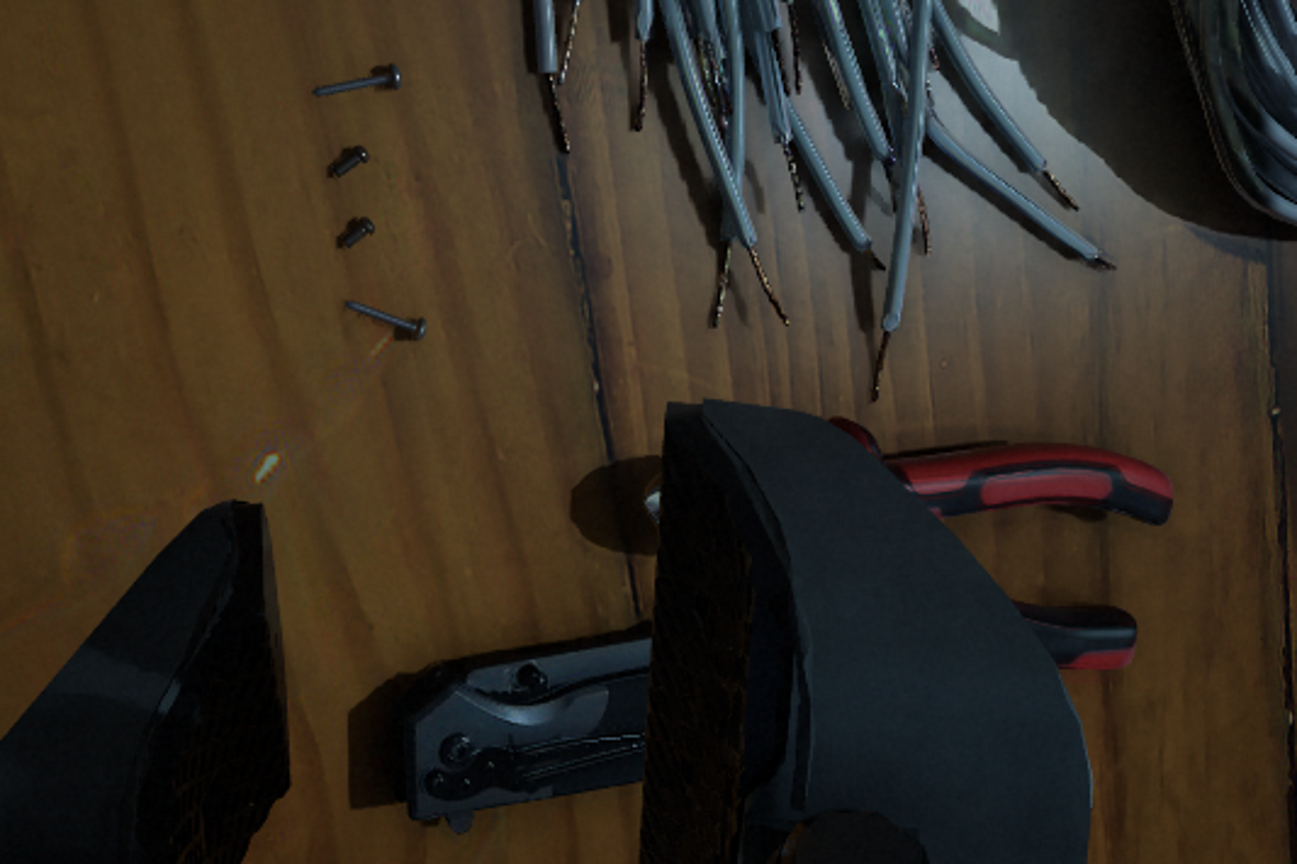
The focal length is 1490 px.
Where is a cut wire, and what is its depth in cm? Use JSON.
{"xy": [879, 142], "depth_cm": 35.5}
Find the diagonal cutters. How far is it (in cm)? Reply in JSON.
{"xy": [1140, 490], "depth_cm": 38.8}
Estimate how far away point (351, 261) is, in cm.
32.1
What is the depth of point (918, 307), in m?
0.38
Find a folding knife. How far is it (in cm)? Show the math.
Pixel: (543, 719)
Opposite edges: (514, 657), (536, 800)
Apparent size = √((536 - 514)² + (800 - 657)²) = 145 px
Actual size ≈ 3.5 cm
Distance = focal length × actual size / apparent size = 1490 × 3.5 / 145 = 36.0 cm
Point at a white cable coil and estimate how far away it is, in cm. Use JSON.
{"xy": [1237, 15], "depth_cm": 34.5}
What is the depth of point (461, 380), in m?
0.34
